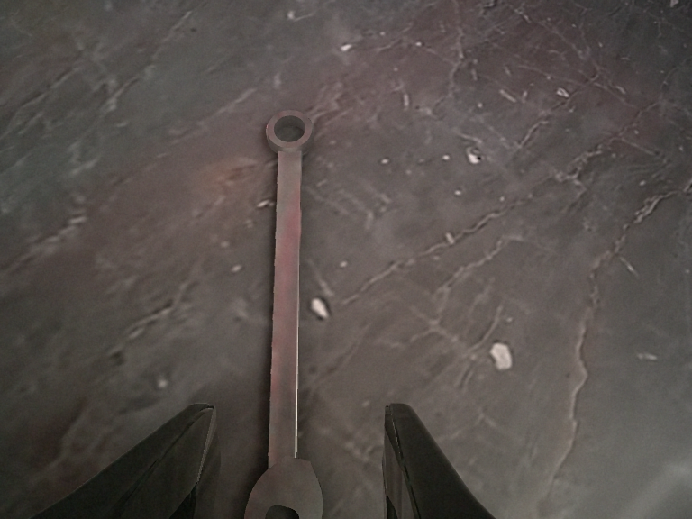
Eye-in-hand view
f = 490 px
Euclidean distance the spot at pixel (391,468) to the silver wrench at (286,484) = 73 mm
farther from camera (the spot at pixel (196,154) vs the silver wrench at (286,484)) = the spot at pixel (196,154)
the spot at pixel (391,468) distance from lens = 74 mm
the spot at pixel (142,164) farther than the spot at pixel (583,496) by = 37 mm
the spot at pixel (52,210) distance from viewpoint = 171 mm
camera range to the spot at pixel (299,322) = 154 mm
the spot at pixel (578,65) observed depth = 196 mm
